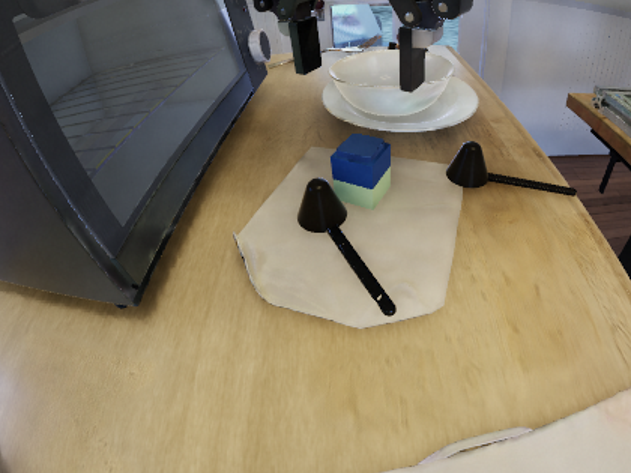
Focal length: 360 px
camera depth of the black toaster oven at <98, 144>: 6.5in
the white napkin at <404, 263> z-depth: 8.5in
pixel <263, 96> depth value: 17.1in
